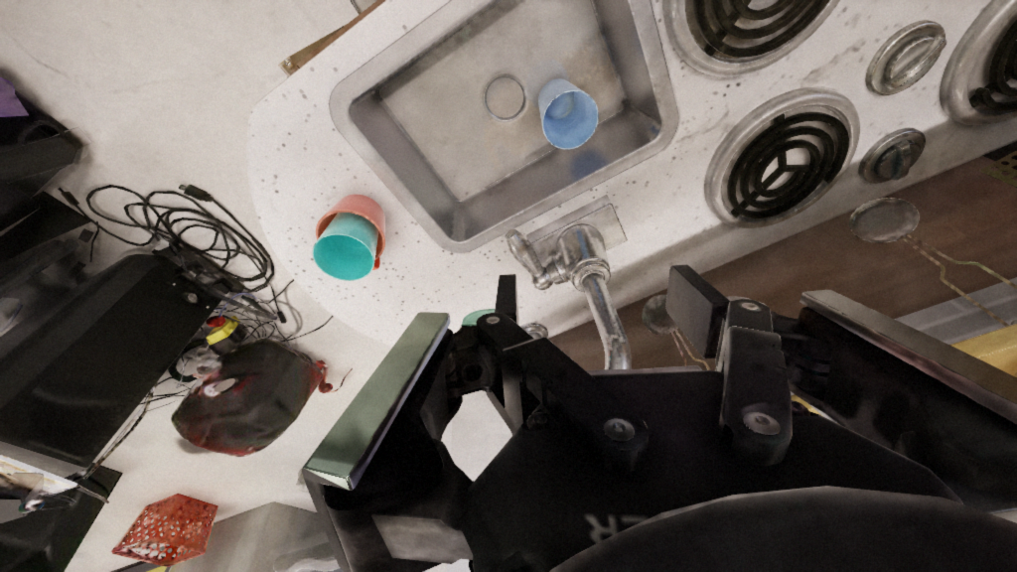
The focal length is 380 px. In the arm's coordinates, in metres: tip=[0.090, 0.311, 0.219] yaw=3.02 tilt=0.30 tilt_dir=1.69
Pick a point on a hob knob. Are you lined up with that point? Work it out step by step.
Hob knob: at (900, 63)
Spot straight below the gripper: (522, 98)
Gap right in the picture ≈ 0.296 m
Gap up in the picture ≈ 0.020 m
Picture right, in the arm's axes = (cos(yaw), sin(yaw)) = (cos(3.02), sin(3.02)) = (-0.993, 0.121)
Picture up, in the arm's axes = (-sin(yaw), cos(yaw)) = (-0.121, -0.993)
Move = gap right · picture right + gap up · picture up = 0.296 · (-0.993, 0.121) + 0.020 · (-0.121, -0.993) = (-0.296, 0.016) m
Target = tip + move = (0.090, 0.311) + (-0.296, 0.016) = (-0.206, 0.327) m
Distance to move = √((-0.296)² + 0.016²) = 0.296 m
Lined up (within 0.02 m)? 0.296 ≥ 0.02, so no
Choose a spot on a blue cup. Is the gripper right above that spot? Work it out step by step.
Blue cup: at (556, 108)
Spot straight below the gripper: (522, 98)
Gap right in the picture ≈ 0.034 m
Gap up in the picture ≈ -0.012 m
Picture right, in the arm's axes = (cos(yaw), sin(yaw)) = (cos(3.02), sin(3.02)) = (-0.993, 0.121)
Picture up, in the arm's axes = (-sin(yaw), cos(yaw)) = (-0.121, -0.993)
Move = gap right · picture right + gap up · picture up = 0.034 · (-0.993, 0.121) + (-0.012) · (-0.121, -0.993) = (-0.032, 0.016) m
Target = tip + move = (0.090, 0.311) + (-0.032, 0.016) = (0.058, 0.327) m
Distance to move = √((-0.032)² + 0.016²) = 0.036 m
Lined up (within 0.02 m)? 0.036 ≥ 0.02, so no
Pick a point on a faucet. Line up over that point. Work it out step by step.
Faucet: at (623, 359)
Spot straight below the gripper: (522, 98)
Gap right in the picture ≈ 0.042 m
Gap up in the picture ≈ -0.115 m
Picture right, in the arm's axes = (cos(yaw), sin(yaw)) = (cos(3.02), sin(3.02)) = (-0.993, 0.121)
Picture up, in the arm's axes = (-sin(yaw), cos(yaw)) = (-0.121, -0.993)
Move = gap right · picture right + gap up · picture up = 0.042 · (-0.993, 0.121) + (-0.115) · (-0.121, -0.993) = (-0.028, 0.119) m
Target = tip + move = (0.090, 0.311) + (-0.028, 0.119) = (0.062, 0.430) m
Distance to move = √((-0.028)² + 0.119²) = 0.122 m
Lined up to begin with (within 0.02 m)? 0.122 ≥ 0.02, so no
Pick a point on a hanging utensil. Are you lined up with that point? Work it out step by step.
Hanging utensil: at (879, 218)
Spot straight below the gripper: (522, 98)
Gap right in the picture ≈ 0.293 m
Gap up in the picture ≈ -0.088 m
Picture right, in the arm's axes = (cos(yaw), sin(yaw)) = (cos(3.02), sin(3.02)) = (-0.993, 0.121)
Picture up, in the arm's axes = (-sin(yaw), cos(yaw)) = (-0.121, -0.993)
Move = gap right · picture right + gap up · picture up = 0.293 · (-0.993, 0.121) + (-0.088) · (-0.121, -0.993) = (-0.280, 0.123) m
Target = tip + move = (0.090, 0.311) + (-0.280, 0.123) = (-0.190, 0.434) m
Distance to move = √((-0.280)² + 0.123²) = 0.306 m
Lined up (within 0.02 m)? 0.306 ≥ 0.02, so no
